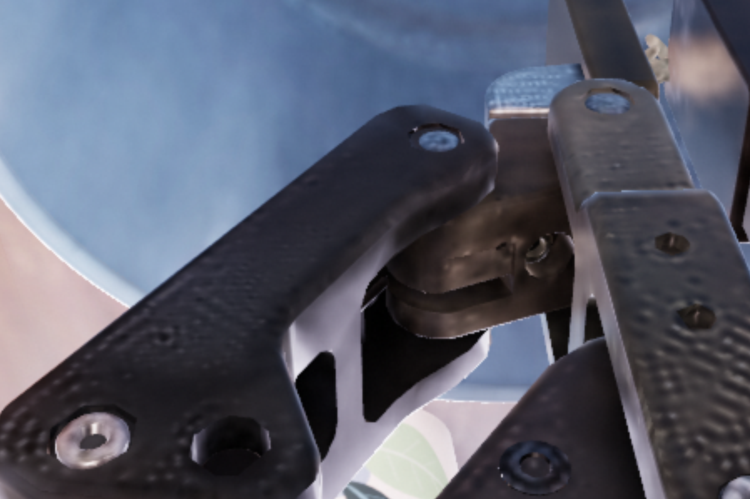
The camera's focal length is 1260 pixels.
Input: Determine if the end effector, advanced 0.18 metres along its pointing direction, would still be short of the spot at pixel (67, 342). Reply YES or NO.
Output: NO.
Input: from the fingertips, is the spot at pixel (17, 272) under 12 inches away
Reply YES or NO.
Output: YES.
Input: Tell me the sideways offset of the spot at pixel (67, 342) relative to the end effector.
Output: Left by 117 millimetres.
